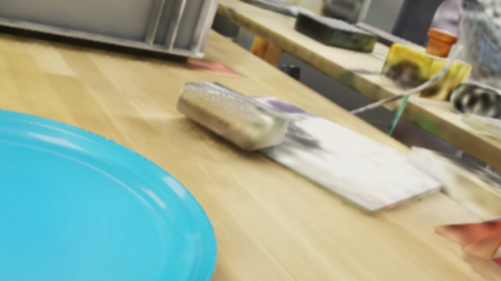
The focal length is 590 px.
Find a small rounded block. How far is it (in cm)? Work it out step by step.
Position in the image: (239, 125)
Edge pixels: (180, 92), (283, 139)
Span in pixels = sqrt((283 - 180)^2 + (139 - 92)^2) = 113 px
Actual span: about 7.8 cm
Distance from the camera = focal length * actual span / span in pixels = 590 * 7.8 / 113 = 40.7 cm
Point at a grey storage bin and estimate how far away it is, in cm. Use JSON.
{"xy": [146, 1], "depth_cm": 55.3}
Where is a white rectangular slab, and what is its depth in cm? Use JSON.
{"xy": [338, 156], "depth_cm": 42.5}
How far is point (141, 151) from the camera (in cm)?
34.7
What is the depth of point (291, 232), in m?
0.299
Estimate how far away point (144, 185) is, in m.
0.291
